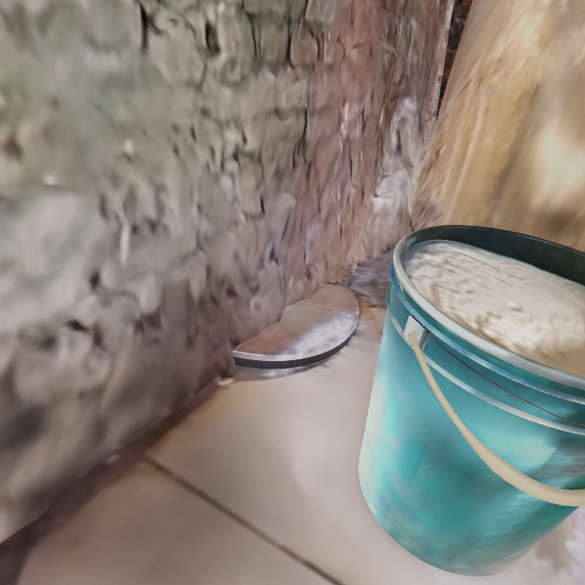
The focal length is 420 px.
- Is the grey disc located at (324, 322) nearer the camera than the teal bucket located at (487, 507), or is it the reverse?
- the teal bucket
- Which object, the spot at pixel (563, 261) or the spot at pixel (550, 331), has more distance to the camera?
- the spot at pixel (563, 261)
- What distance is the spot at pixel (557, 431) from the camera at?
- around 330 millimetres
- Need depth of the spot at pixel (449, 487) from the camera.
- around 418 millimetres
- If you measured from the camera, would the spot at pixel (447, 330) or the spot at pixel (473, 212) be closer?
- the spot at pixel (447, 330)
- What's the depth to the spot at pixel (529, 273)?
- around 543 millimetres
